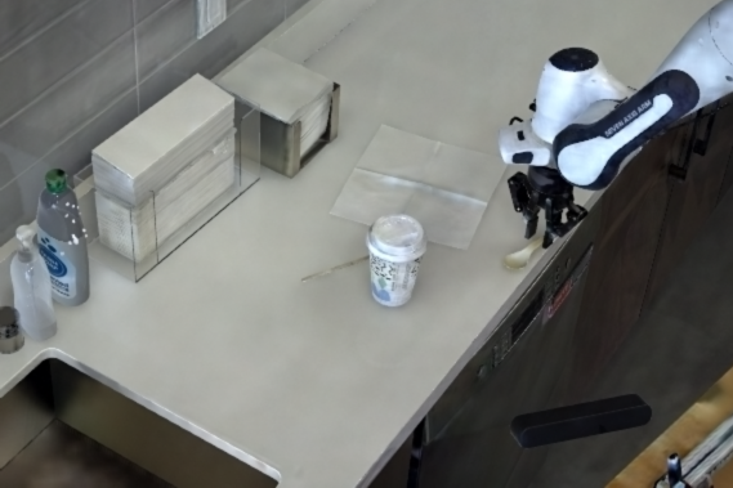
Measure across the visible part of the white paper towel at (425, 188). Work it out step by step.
Real span ≈ 22.9 cm
Opposite edges: (354, 168), (486, 206)
Span in the image = √((486 − 354)² + (206 − 168)²) = 137 px
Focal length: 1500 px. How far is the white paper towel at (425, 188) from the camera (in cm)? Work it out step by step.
Distance from the camera = focal length × real span ÷ span in the image = 1500 × 22.9 ÷ 137 = 250.7 cm
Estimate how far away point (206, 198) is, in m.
2.365
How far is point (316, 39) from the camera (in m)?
2.706
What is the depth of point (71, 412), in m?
2.218
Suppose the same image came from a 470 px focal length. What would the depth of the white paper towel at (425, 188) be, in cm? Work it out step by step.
Distance from the camera = focal length × real span ÷ span in the image = 470 × 22.9 ÷ 137 = 78.6 cm
